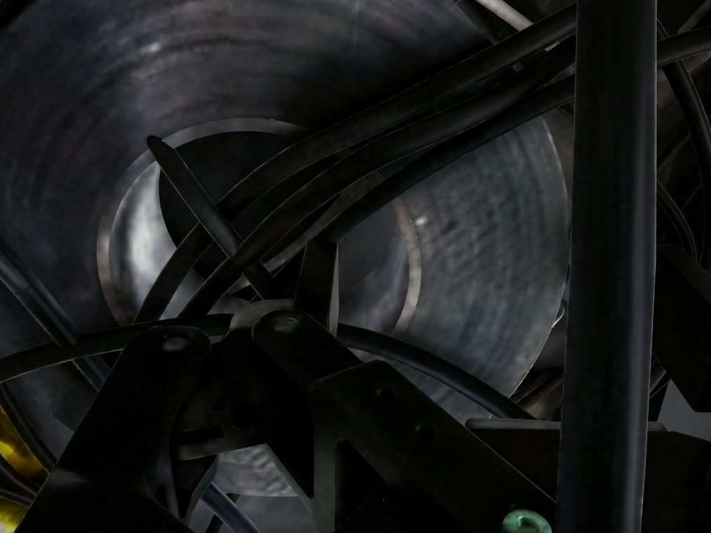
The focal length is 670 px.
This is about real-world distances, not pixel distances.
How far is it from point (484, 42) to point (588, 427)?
4.45 inches

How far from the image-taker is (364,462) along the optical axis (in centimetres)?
10.1

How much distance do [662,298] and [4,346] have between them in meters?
0.166

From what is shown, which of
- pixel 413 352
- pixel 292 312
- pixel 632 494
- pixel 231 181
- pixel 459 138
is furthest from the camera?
pixel 231 181

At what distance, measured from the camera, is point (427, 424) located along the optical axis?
8.6 centimetres

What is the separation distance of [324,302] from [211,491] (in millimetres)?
93

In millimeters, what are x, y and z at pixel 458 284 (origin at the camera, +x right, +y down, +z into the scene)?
(26, 5, 167)

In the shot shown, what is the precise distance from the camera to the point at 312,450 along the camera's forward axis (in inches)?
4.70

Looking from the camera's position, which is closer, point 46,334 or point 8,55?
point 8,55

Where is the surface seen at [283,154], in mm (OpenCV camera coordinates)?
(-16, -25, 148)

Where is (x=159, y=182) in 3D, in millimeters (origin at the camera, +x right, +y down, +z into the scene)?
(-64, -27, 217)

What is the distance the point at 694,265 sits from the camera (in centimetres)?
14.5

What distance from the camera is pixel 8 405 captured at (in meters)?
0.219

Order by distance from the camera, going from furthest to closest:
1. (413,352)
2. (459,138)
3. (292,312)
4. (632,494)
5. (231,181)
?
(231,181)
(413,352)
(459,138)
(292,312)
(632,494)

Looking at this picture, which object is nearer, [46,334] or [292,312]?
[292,312]

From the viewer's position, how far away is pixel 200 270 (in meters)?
0.235

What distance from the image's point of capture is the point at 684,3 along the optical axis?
0.777 feet

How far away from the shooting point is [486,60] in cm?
13.6

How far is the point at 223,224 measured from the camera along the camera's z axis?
0.499 feet

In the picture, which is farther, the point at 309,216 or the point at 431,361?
the point at 309,216

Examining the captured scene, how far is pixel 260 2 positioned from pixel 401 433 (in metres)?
0.097

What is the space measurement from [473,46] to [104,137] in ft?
0.278

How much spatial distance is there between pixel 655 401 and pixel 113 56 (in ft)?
0.968
